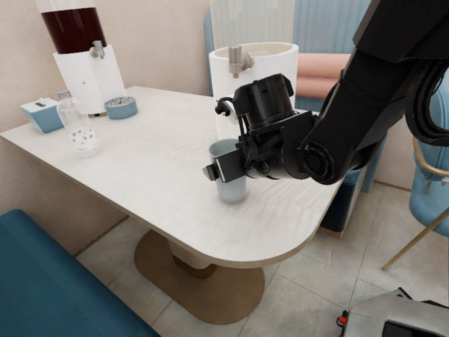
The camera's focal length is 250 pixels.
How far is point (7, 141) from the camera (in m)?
0.921
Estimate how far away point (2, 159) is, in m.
0.991
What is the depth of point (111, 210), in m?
1.469
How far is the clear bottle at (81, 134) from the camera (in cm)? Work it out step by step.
Actual size ~ 16.3 cm
Edge pixels: (66, 99), (92, 156)
Size in the image = sqrt((92 - 66)**2 + (156 - 99)**2) = 63 px
Depth = focal length * actual size / size in the image = 250 * 16.3 / 63 = 64.7 cm
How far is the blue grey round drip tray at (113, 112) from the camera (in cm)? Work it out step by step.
Actual size ~ 11.4 cm
Edge pixels: (106, 111), (137, 106)
Size in the image = sqrt((137 - 106)**2 + (111 - 106)**2) = 31 px
Depth = focal length * actual size / size in the image = 250 * 11.4 / 31 = 91.9 cm
